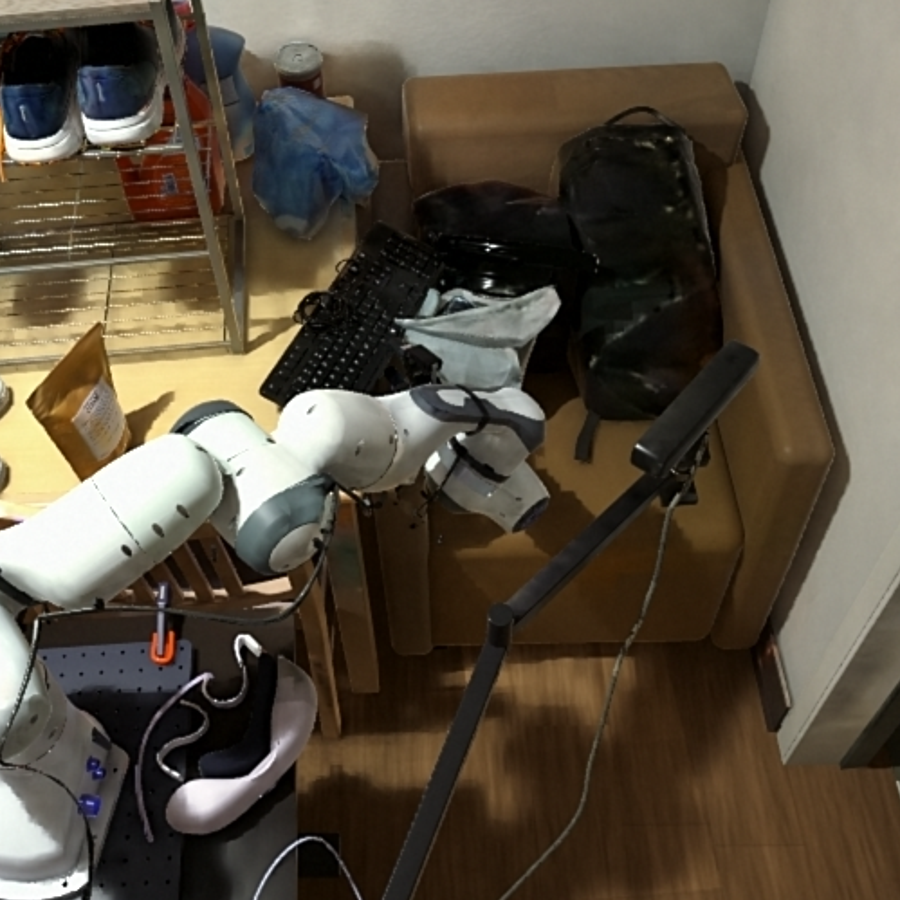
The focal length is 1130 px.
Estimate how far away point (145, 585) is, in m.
1.679
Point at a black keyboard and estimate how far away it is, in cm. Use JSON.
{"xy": [356, 327], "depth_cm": 175.5}
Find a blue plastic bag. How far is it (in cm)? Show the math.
Position in the image: (302, 168)
Opposite edges: (254, 163), (380, 163)
Size in the image = 380 - 254 = 126 px
Actual size ≈ 21.3 cm
Depth = focal length · actual size / size in the image = 1130 · 21.3 / 126 = 191.0 cm
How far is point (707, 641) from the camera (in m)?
2.189
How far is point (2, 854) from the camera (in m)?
1.240
